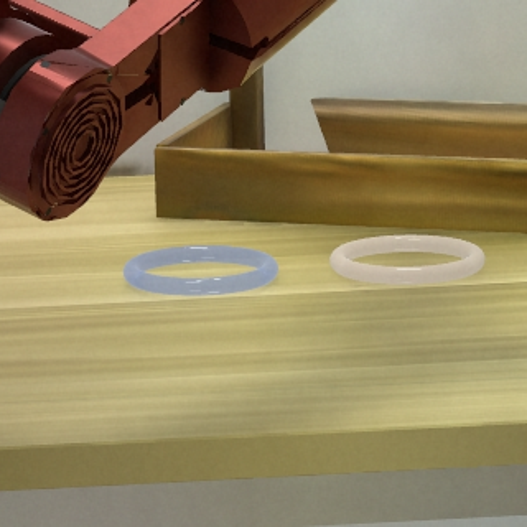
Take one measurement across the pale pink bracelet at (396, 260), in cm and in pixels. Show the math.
True size ≈ 7.2 cm
Endpoints: (329, 260), (483, 260)
Size in the image = 483 - 329 = 154 px
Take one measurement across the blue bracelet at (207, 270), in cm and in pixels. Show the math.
True size ≈ 7.2 cm
Endpoints: (123, 270), (278, 270)
Size in the image = 278 - 123 = 155 px
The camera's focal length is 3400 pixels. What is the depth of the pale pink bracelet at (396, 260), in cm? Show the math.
Depth = focal length * true size / size in the image = 3400 * 7.2 / 154 = 159.0 cm
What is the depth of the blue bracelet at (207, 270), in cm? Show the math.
Depth = focal length * true size / size in the image = 3400 * 7.2 / 155 = 157.9 cm
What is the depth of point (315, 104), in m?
1.82
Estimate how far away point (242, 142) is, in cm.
181.3
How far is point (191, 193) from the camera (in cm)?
170.5
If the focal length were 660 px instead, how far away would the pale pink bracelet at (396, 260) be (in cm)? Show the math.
Depth = focal length * true size / size in the image = 660 * 7.2 / 154 = 30.9 cm
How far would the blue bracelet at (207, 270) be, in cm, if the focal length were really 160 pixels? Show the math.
Depth = focal length * true size / size in the image = 160 * 7.2 / 155 = 7.4 cm
